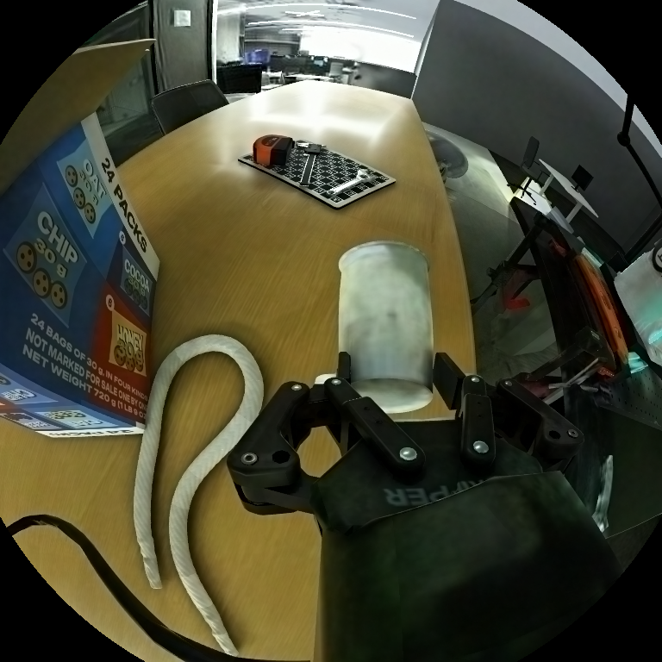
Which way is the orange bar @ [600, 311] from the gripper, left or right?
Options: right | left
right
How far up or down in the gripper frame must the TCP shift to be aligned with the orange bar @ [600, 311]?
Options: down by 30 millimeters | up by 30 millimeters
up by 30 millimeters
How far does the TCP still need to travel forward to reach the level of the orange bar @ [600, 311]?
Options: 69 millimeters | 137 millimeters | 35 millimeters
69 millimeters
